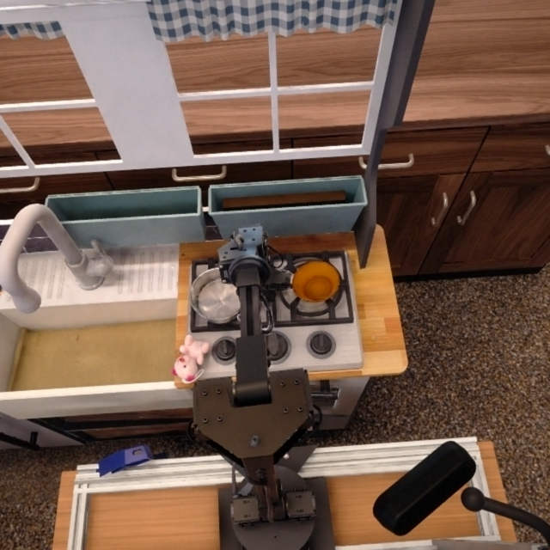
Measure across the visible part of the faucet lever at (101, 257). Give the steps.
Actual size ≈ 5.2 cm
Edges: (101, 246), (103, 276)
Apparent size = √((103 − 101)² + (276 − 246)²) = 30 px
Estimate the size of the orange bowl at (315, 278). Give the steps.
Actual size ≈ 8.0 cm
Edges: (292, 281), (339, 281)
Apparent size = 339 − 292 = 47 px
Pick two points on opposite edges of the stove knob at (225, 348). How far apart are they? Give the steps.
Actual size ≈ 3.4 cm
Edges: (225, 339), (225, 360)
Apparent size = 360 − 339 = 21 px
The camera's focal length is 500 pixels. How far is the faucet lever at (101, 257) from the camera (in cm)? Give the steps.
Distance from the camera = focal length × actual size / apparent size = 500 × 5.2 / 30 = 86.7 cm
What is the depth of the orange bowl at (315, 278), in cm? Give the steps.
Distance from the camera = focal length × actual size / apparent size = 500 × 8.0 / 47 = 85.1 cm
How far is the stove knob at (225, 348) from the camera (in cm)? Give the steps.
Distance from the camera = focal length × actual size / apparent size = 500 × 3.4 / 21 = 81.0 cm
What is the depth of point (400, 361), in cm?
82.1
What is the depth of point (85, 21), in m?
0.531
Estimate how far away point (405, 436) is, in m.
1.274
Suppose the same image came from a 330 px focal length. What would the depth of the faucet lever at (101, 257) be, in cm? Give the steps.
Distance from the camera = focal length × actual size / apparent size = 330 × 5.2 / 30 = 57.2 cm
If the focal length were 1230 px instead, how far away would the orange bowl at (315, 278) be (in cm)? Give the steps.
Distance from the camera = focal length × actual size / apparent size = 1230 × 8.0 / 47 = 209.4 cm
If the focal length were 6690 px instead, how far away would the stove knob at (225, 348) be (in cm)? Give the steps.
Distance from the camera = focal length × actual size / apparent size = 6690 × 3.4 / 21 = 1083.1 cm
